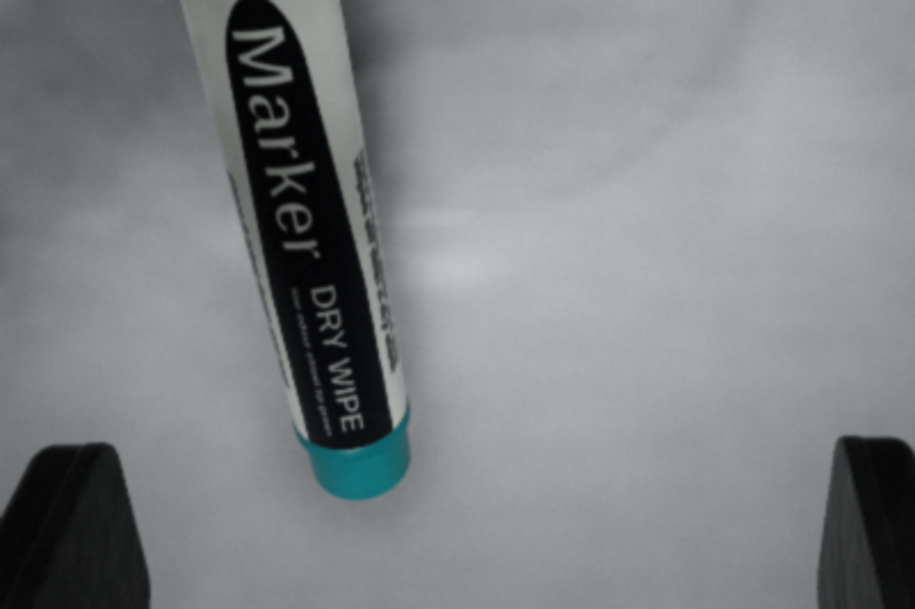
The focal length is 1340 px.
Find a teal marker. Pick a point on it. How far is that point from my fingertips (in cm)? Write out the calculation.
Where the fingertips would meet: at (483, 470), depth ≈ 12.7 cm
Teal marker: at (327, 354), depth ≈ 16.5 cm
Forward = object depth - fingertip depth = 16.5 - 12.7 = 3.8 cm
Right of the fingertips ≈ -2.2 cm
Down from the fingertips ≈ -0.9 cm
Distance = √(forward² + right² + down²) = √(3.8² + (-2.2)² + (-0.9)²) = 4.5 cm
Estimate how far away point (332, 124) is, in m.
0.145
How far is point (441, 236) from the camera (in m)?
0.197
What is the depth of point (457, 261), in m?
0.199
